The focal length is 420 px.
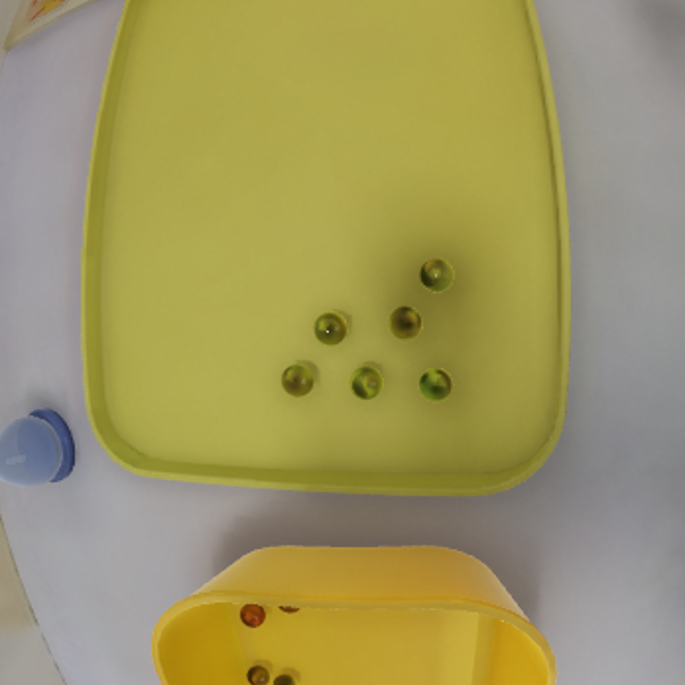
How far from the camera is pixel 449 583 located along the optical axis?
0.391ft

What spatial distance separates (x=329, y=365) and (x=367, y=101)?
0.375 ft

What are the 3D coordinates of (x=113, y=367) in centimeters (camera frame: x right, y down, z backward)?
(-11.0, 0.9, -18.3)

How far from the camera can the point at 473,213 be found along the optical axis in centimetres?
15.8

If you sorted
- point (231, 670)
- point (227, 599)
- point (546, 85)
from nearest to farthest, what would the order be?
point (227, 599)
point (546, 85)
point (231, 670)

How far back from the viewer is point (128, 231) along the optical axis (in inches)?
7.10

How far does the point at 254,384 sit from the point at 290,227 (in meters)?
0.066

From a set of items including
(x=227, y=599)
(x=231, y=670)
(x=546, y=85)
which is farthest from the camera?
(x=231, y=670)

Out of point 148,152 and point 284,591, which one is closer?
point 284,591

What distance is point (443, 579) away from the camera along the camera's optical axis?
123 mm

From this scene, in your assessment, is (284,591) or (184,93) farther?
(184,93)

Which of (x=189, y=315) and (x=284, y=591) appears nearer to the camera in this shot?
(x=284, y=591)

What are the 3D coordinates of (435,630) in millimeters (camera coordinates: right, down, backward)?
(45, 136, -165)

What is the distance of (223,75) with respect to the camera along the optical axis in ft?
0.564

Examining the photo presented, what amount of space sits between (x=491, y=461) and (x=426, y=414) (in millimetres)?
34

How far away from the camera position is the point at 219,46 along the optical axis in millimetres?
172

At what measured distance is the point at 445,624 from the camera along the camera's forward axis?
0.164m

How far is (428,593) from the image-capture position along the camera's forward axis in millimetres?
112

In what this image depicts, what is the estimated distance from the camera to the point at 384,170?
163 mm

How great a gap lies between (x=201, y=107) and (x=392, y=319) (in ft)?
0.446

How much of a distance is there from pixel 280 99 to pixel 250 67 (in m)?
0.026

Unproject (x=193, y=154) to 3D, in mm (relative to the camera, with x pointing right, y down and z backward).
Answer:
(-67, -88, -175)

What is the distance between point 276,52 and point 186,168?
0.070 metres
